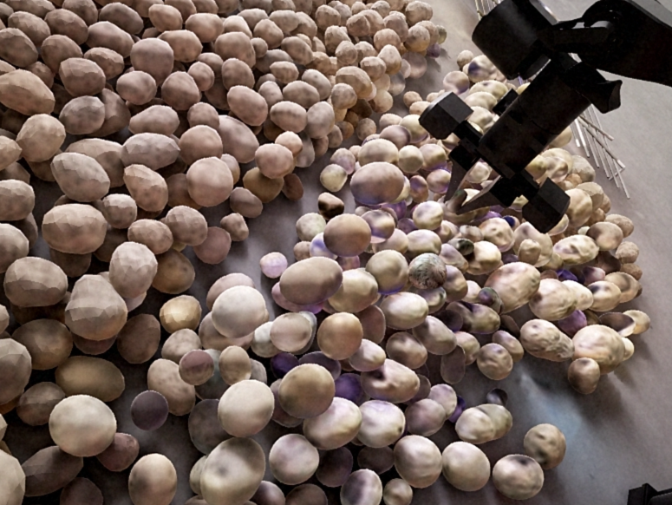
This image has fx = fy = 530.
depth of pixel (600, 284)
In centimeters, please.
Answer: Approximately 76.5 cm.
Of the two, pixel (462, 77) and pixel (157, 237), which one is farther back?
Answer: Pixel (462, 77) is further away.
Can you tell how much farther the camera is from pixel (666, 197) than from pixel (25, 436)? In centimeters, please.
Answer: 73.9 cm more distance.
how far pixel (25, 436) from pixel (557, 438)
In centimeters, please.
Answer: Roughly 50.1 cm in a straight line.
